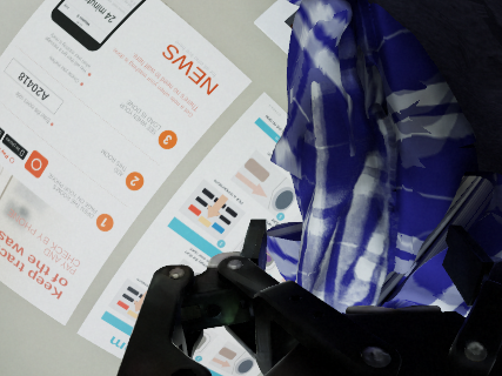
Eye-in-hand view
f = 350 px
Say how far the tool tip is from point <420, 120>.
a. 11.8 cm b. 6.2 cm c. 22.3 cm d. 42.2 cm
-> b
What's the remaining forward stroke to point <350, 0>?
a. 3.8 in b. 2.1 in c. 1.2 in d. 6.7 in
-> c
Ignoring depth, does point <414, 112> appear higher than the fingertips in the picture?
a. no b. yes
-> b
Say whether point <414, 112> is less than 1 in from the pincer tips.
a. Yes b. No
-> b
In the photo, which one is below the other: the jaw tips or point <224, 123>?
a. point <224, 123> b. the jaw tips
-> b
